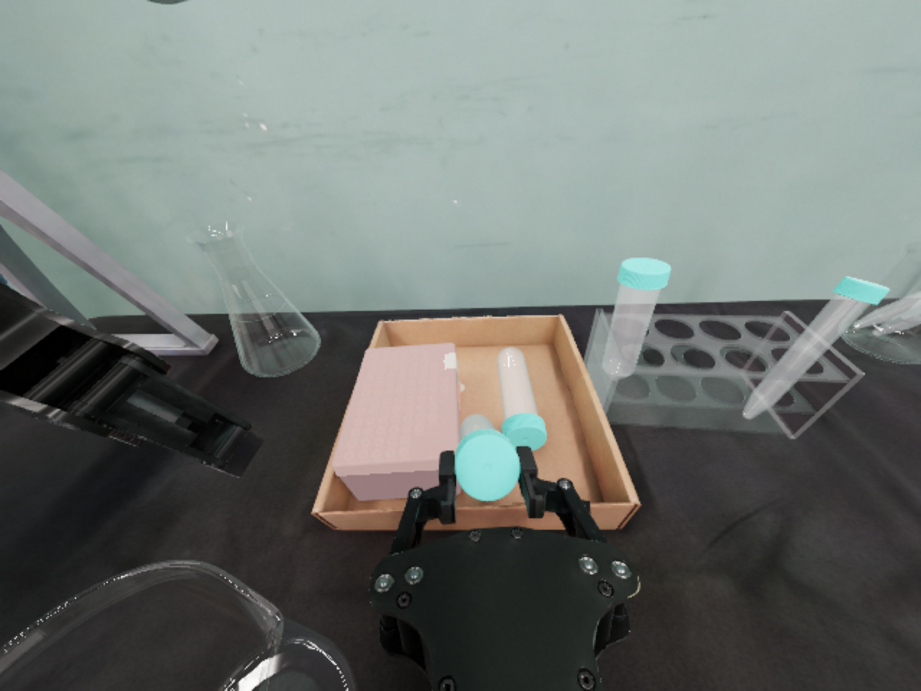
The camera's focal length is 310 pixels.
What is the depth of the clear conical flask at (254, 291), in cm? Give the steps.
True size ≈ 15.6 cm
Opposite edges: (223, 223), (290, 372)
Size in pixels = sqrt((290 - 223)^2 + (372 - 223)^2) = 163 px
Depth = focal length * true size / size in pixels = 310 * 15.6 / 163 = 29.7 cm
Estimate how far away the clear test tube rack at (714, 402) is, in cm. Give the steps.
True size ≈ 9.8 cm
Opposite edges: (718, 430), (728, 315)
Size in pixels = sqrt((728 - 718)^2 + (430 - 315)^2) = 115 px
Depth = focal length * true size / size in pixels = 310 * 9.8 / 115 = 26.4 cm
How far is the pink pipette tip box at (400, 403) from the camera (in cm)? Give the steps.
True size ≈ 12.3 cm
Opposite edges: (392, 497), (405, 345)
Size in pixels = sqrt((405 - 392)^2 + (497 - 345)^2) = 153 px
Depth = focal length * true size / size in pixels = 310 * 12.3 / 153 = 24.9 cm
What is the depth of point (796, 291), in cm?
69.2
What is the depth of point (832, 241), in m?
0.616
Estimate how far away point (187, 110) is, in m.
0.524
